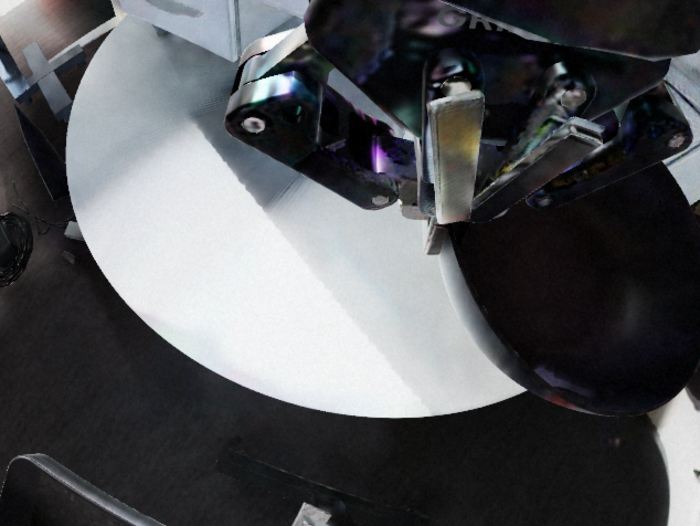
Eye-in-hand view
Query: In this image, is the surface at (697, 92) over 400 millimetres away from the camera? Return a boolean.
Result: False
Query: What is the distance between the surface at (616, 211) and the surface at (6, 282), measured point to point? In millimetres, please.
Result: 1564 millimetres
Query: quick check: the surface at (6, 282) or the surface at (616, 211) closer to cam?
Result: The surface at (616, 211)
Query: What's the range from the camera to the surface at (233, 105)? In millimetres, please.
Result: 85 millimetres
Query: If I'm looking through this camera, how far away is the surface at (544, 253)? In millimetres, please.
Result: 223 millimetres
